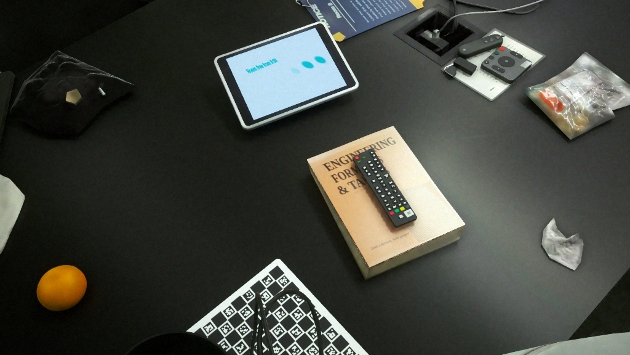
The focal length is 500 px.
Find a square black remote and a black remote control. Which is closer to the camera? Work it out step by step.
Square black remote: pixel (508, 68), depth ≈ 107.5 cm
Black remote control: pixel (381, 180), depth ≈ 87.7 cm
Comparison: 87.7 < 107.5
Closer: black remote control
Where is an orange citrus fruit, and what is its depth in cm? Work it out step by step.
Location: (71, 287)
Edges: (46, 272), (76, 303)
Size in pixels = sqrt((76 - 46)^2 + (303 - 272)^2) = 43 px
Real size ≈ 7.2 cm
Distance from the camera = focal length * real size / size in pixels = 500 * 7.2 / 43 = 83.7 cm
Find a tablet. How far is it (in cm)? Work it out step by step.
Location: (265, 76)
Edges: (228, 95), (342, 52)
Size in pixels = sqrt((342 - 228)^2 + (95 - 52)^2) = 122 px
Real size ≈ 26.3 cm
Distance from the camera = focal length * real size / size in pixels = 500 * 26.3 / 122 = 107.8 cm
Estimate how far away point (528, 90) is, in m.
1.021
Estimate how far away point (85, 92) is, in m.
1.073
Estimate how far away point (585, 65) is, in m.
1.050
